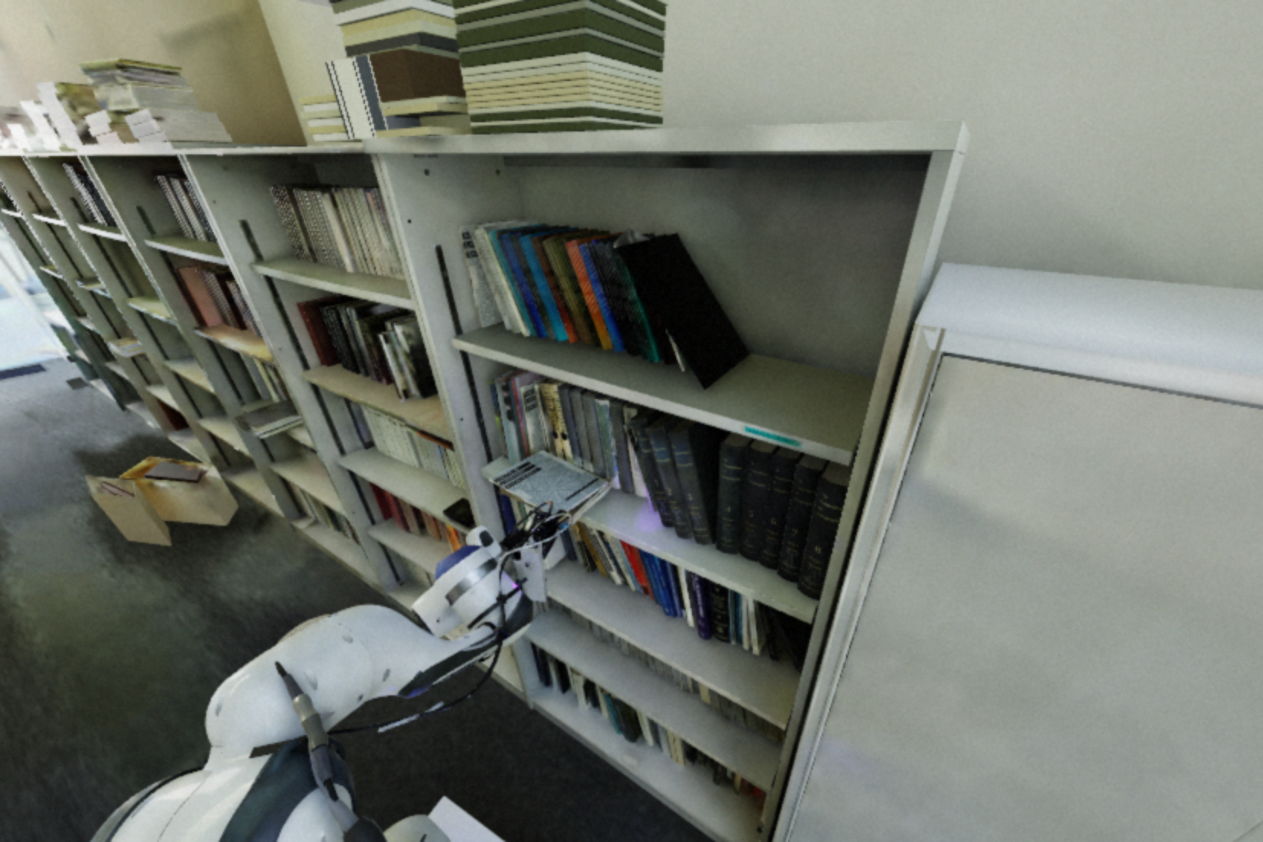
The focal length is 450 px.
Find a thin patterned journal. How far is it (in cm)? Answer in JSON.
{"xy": [555, 482], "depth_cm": 114.8}
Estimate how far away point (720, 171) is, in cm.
90.0
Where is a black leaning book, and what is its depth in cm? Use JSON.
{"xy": [715, 353], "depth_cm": 92.5}
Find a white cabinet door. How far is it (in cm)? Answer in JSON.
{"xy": [1146, 587], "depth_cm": 44.9}
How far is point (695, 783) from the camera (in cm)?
158.5
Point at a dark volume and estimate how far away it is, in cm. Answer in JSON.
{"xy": [768, 547], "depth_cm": 95.2}
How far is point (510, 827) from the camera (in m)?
1.542
